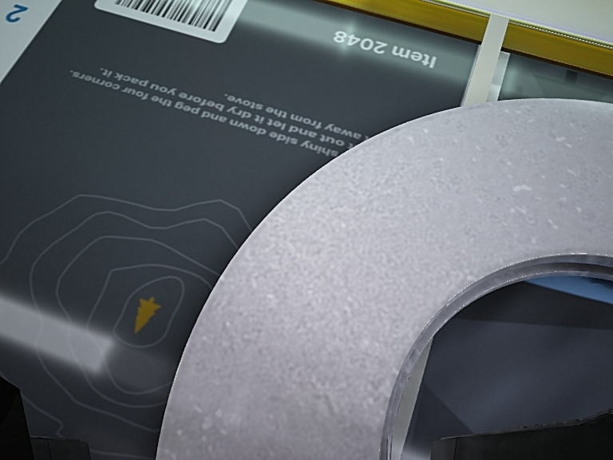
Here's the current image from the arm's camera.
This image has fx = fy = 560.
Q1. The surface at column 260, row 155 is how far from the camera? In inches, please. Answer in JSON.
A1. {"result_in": 6.7}

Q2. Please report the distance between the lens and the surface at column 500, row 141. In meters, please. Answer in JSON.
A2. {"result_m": 0.153}

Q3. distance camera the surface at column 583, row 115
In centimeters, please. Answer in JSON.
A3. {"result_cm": 15.6}

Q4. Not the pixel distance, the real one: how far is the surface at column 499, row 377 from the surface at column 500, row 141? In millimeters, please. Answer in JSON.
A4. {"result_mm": 63}

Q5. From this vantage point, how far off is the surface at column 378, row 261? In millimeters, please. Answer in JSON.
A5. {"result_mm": 138}

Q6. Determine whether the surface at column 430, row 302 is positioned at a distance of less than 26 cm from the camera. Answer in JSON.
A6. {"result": true}

